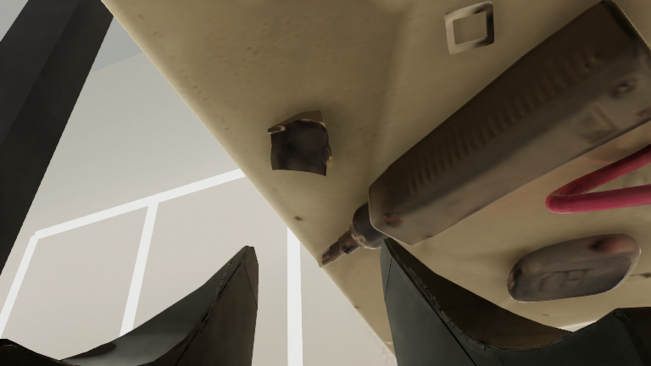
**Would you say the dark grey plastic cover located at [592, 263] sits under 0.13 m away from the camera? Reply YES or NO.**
NO.

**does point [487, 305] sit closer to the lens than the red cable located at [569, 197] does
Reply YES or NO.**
YES.

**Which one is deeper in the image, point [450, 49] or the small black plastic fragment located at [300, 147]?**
Of the pair the small black plastic fragment located at [300, 147] and point [450, 49], the one farther out is the small black plastic fragment located at [300, 147].

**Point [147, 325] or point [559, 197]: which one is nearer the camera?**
Looking at point [147, 325] and point [559, 197], the camera sits closer to point [147, 325].

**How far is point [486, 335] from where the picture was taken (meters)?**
Point [486, 335] is at a depth of 0.073 m.

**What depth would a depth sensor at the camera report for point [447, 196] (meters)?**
From where the picture was taken, point [447, 196] is about 0.166 m away.

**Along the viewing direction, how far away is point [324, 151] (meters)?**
Seen from the camera, point [324, 151] lies at a depth of 0.173 m.

